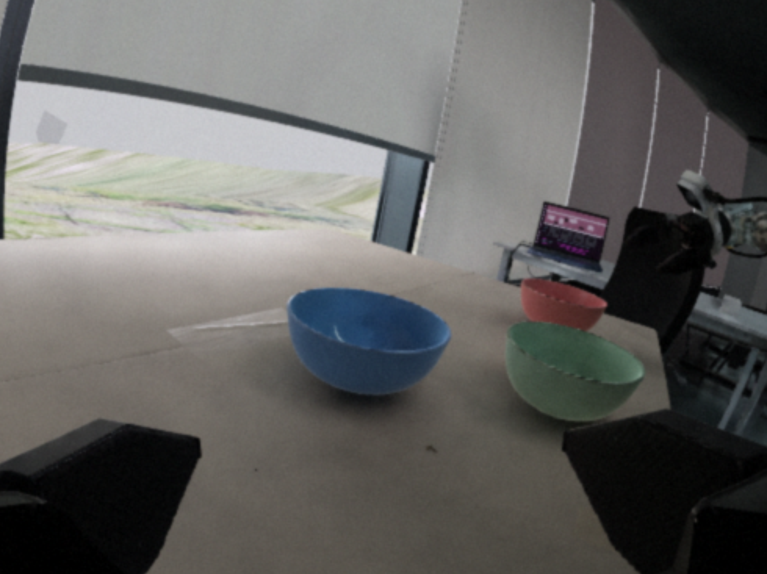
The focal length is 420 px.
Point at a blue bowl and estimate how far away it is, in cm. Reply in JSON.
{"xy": [370, 362], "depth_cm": 26.7}
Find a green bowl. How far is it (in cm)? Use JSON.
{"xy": [565, 358], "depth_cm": 38.0}
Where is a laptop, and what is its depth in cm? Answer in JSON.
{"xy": [586, 265], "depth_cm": 162.3}
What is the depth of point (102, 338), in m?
0.297
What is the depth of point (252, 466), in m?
0.207
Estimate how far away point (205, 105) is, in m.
0.876
